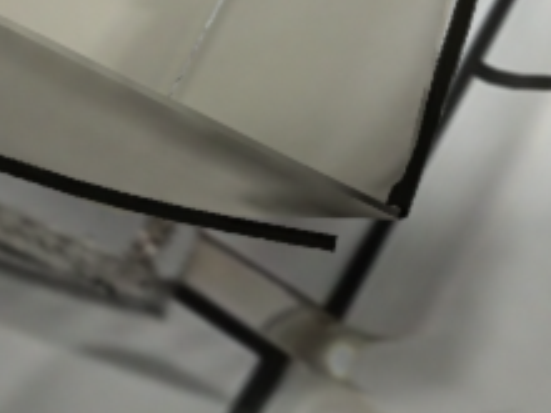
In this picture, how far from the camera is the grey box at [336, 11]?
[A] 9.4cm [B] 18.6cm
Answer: [B]
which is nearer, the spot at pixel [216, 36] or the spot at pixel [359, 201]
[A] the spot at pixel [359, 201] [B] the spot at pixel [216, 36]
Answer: [A]
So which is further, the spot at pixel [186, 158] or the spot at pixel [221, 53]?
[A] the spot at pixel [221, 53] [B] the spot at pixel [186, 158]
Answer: [A]
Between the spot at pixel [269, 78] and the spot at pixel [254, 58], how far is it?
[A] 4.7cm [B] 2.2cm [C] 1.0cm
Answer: [C]
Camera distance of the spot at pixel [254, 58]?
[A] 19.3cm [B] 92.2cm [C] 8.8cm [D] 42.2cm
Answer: [A]
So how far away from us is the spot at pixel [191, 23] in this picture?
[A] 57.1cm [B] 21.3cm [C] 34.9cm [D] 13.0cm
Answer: [B]
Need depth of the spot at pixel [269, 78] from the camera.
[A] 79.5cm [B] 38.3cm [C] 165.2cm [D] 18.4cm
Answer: [D]
